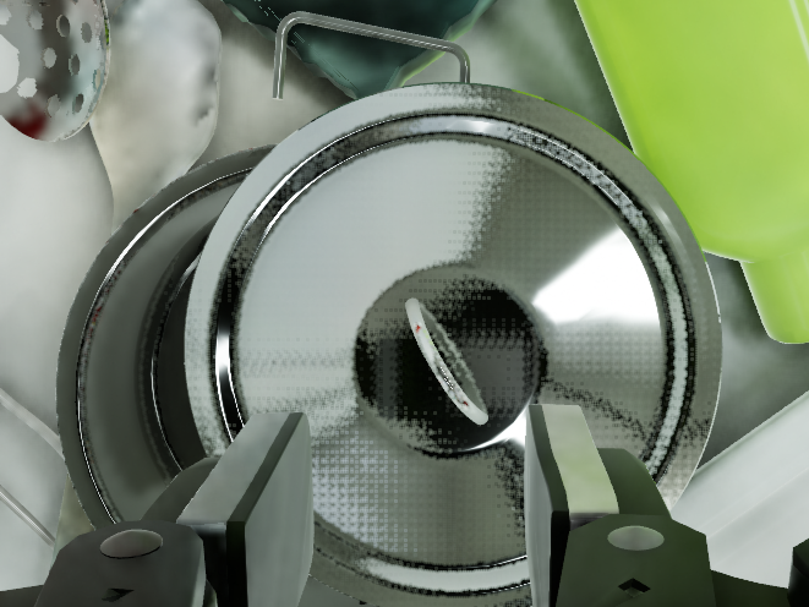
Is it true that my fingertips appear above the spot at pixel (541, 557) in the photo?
Yes.
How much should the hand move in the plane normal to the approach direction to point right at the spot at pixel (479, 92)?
Right by 0.9 cm and up by 4.7 cm.
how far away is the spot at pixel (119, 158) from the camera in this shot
Approx. 21.1 cm.
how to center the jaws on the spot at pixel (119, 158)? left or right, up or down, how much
Left by 6.7 cm and up by 3.3 cm.
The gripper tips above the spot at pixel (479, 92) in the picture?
No.
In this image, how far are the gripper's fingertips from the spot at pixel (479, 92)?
Approx. 7.4 cm.
